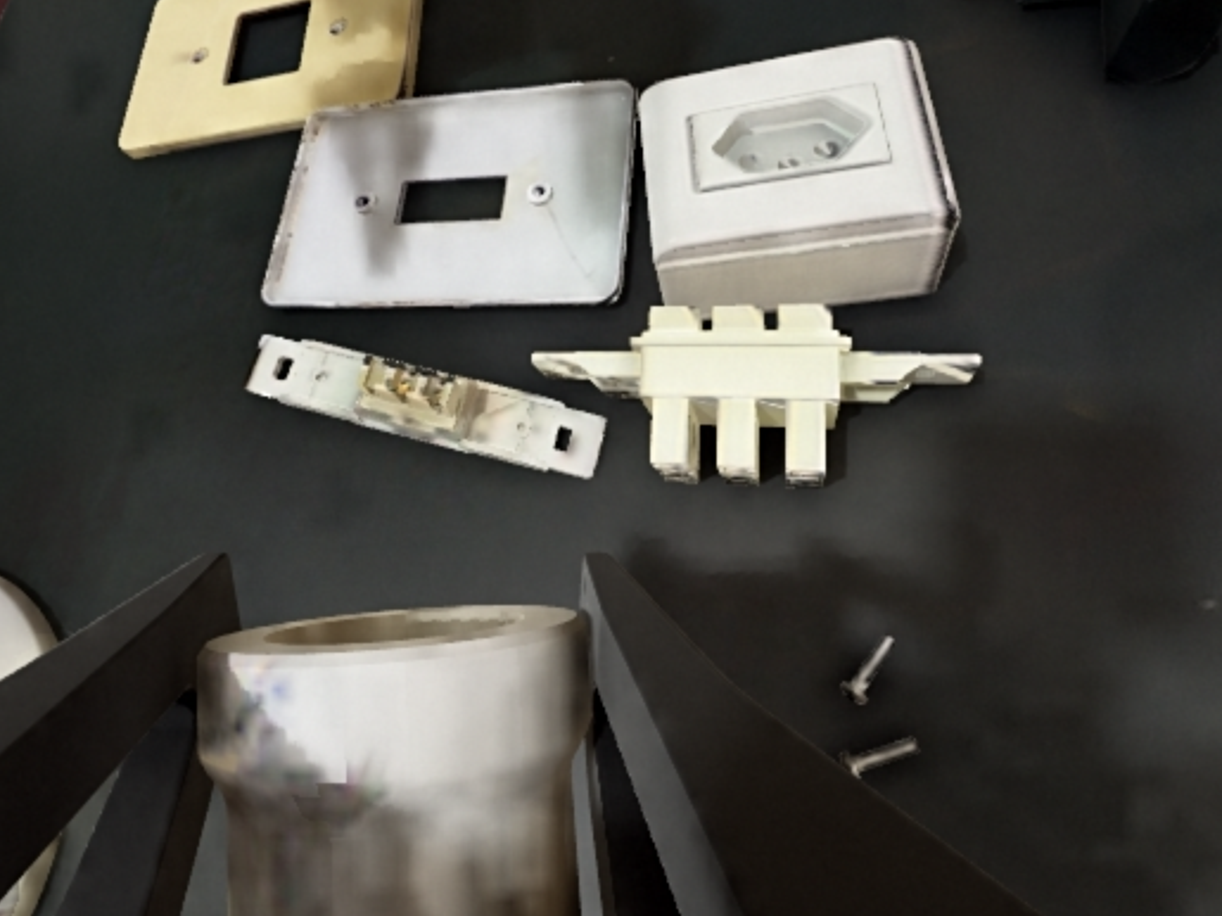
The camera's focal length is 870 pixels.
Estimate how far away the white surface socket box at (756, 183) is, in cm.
19.7
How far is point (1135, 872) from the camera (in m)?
0.169
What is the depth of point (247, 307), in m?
0.295
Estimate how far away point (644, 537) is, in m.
0.224
